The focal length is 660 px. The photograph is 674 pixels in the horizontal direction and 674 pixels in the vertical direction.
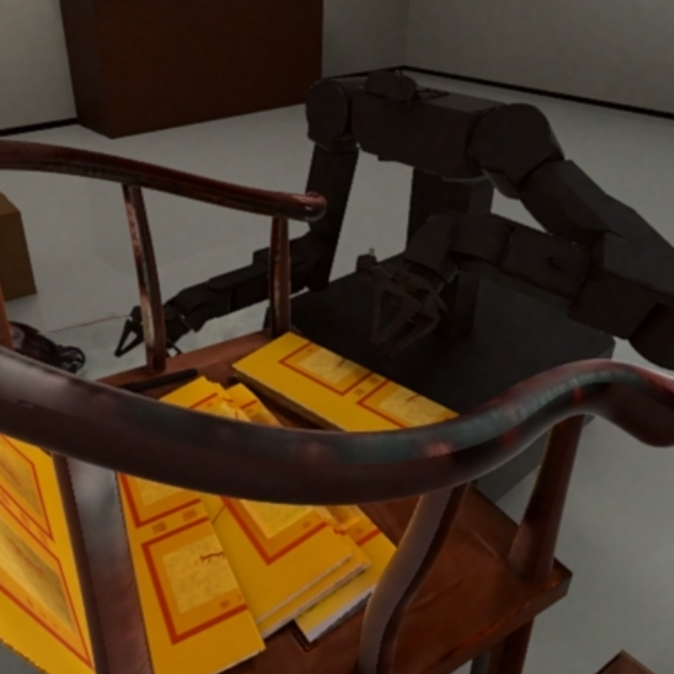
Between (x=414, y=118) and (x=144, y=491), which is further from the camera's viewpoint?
(x=414, y=118)

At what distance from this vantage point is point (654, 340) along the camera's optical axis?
0.848m

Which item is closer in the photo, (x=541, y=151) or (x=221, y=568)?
(x=221, y=568)

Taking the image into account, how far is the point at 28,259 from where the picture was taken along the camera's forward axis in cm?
195.9

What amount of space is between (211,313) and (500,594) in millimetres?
841

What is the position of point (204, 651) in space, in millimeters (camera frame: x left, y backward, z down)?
(114, -571, 267)

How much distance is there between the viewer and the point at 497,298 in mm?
1598

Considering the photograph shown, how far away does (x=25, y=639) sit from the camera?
0.428 meters

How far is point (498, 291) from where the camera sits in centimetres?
163.0

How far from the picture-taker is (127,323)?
4.287 feet

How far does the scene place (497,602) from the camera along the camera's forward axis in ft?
2.104

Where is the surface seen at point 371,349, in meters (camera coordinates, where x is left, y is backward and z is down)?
(-0.071, -1.387, 0.024)

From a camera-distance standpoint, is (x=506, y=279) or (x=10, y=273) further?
(x=10, y=273)

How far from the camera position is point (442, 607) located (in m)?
0.633

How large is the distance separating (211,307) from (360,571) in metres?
0.780

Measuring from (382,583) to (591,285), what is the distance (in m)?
0.497

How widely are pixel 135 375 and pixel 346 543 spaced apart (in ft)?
1.380
